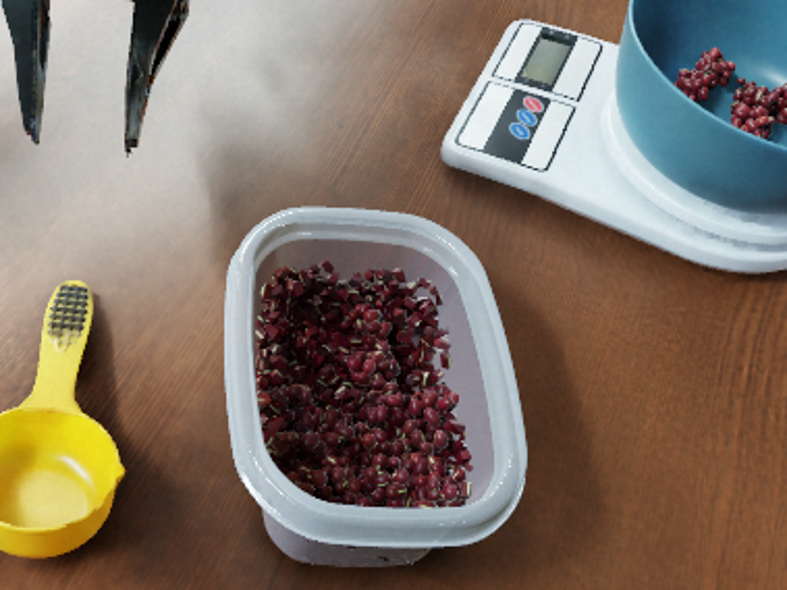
Q1. Let's figure out how wide the translucent plastic container is.
A1. 12.1 centimeters.

Q2. Distance of the yellow scoop at pixel (21, 466) relative to the translucent plastic container at pixel (424, 250)?
A2. 20.6 centimeters.

Q3. Depth estimate for the translucent plastic container, please.
A3. 49.9 centimeters.

